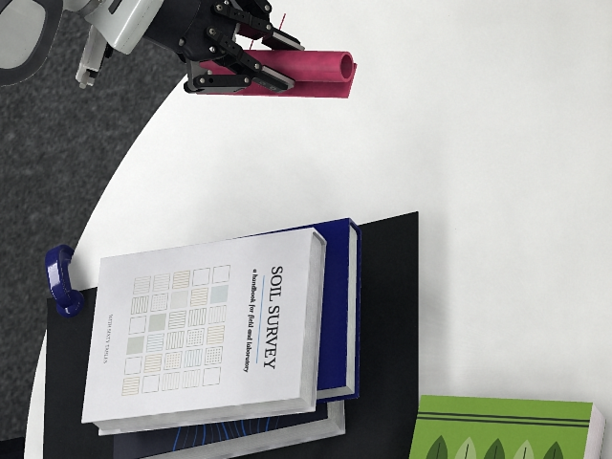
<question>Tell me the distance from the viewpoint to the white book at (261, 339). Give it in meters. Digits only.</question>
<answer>2.30</answer>
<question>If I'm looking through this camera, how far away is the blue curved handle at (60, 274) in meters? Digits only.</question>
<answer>2.55</answer>
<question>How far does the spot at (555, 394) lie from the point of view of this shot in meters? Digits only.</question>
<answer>2.28</answer>
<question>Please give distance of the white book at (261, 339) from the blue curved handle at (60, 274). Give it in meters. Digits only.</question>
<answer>0.33</answer>
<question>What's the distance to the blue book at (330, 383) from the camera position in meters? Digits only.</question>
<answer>2.29</answer>
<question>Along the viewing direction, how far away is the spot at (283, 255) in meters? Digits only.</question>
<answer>2.33</answer>
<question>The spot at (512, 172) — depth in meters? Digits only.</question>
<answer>2.41</answer>
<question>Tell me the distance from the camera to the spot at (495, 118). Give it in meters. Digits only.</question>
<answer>2.44</answer>
